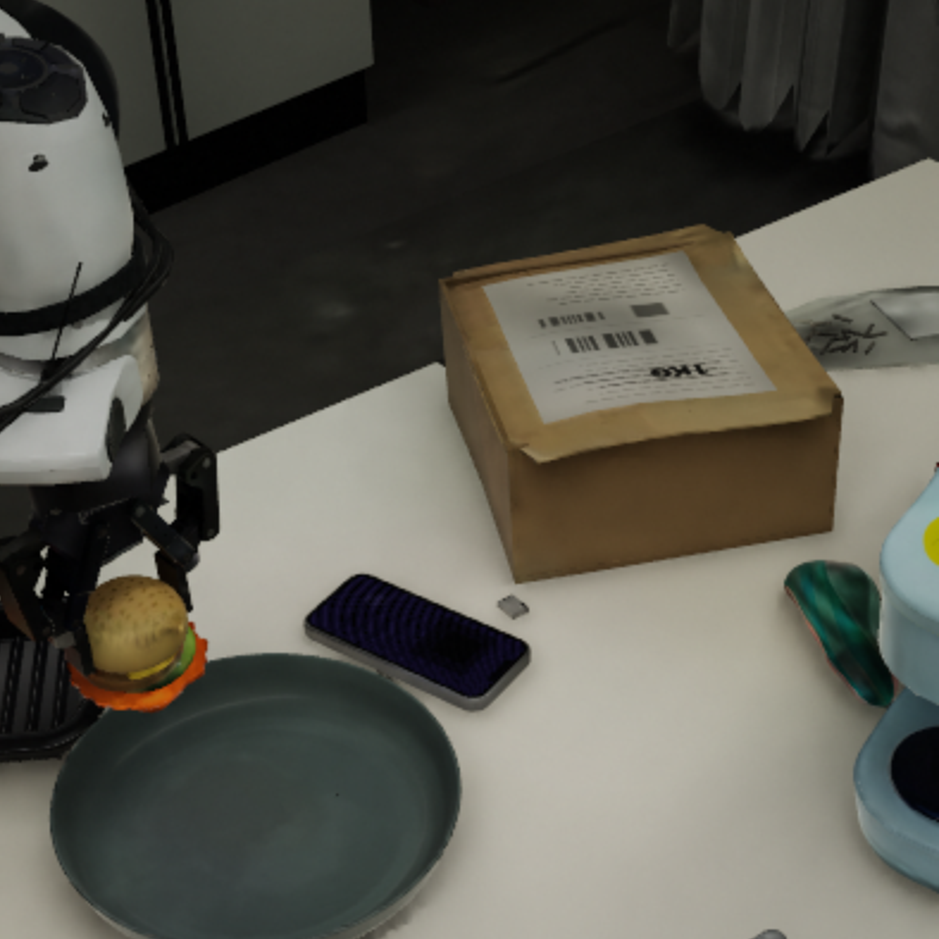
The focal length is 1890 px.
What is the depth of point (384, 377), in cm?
294.3
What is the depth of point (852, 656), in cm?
120.8
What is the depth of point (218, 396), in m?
2.936
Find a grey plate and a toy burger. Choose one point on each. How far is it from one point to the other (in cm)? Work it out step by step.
Grey plate: pixel (291, 859), depth ~ 114.6 cm
Toy burger: pixel (129, 673), depth ~ 106.1 cm
Offset across the image ~ 14.7 cm
Depth offset = 114.6 - 106.1 = 8.5 cm
Straight-line distance = sqrt(offset across the image**2 + depth offset**2) = sqrt(14.7**2 + 8.5**2) = 17.0 cm
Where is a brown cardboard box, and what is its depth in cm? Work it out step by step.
Pixel: (635, 387)
Opposite edges: (460, 430), (822, 368)
Apparent size = sqrt((822 - 460)**2 + (430 - 368)**2) = 367 px
Actual size ~ 27.3 cm
Depth = focal length * actual size / apparent size = 1890 * 27.3 / 367 = 140.6 cm
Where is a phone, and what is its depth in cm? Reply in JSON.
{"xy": [392, 637], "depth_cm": 128.7}
